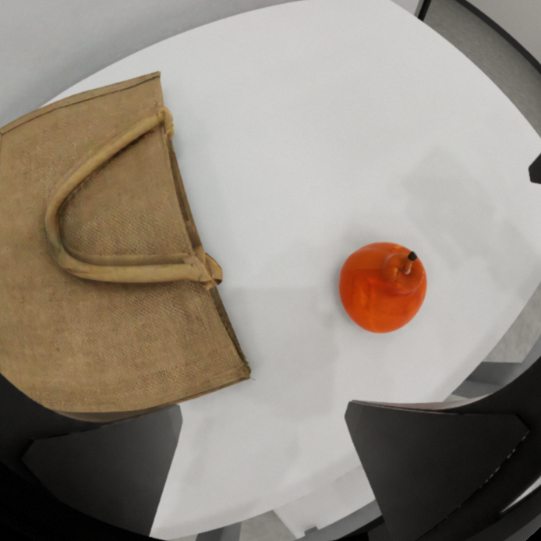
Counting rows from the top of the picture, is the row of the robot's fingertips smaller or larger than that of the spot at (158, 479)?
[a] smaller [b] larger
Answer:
[a] smaller
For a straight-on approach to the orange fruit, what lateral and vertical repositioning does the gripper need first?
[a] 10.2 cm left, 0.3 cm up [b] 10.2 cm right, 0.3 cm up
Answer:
[b] 10.2 cm right, 0.3 cm up
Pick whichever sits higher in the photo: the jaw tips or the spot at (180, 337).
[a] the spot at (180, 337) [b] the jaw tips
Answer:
[a] the spot at (180, 337)
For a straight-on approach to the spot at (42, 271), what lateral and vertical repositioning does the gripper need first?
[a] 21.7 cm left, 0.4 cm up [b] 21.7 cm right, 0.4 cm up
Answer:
[a] 21.7 cm left, 0.4 cm up
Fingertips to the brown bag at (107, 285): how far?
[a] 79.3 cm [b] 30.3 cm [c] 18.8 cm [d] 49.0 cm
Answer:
[c] 18.8 cm
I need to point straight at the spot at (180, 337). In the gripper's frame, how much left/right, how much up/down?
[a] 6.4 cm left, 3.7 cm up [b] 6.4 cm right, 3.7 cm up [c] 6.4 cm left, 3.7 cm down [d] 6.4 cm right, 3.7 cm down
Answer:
[c] 6.4 cm left, 3.7 cm down
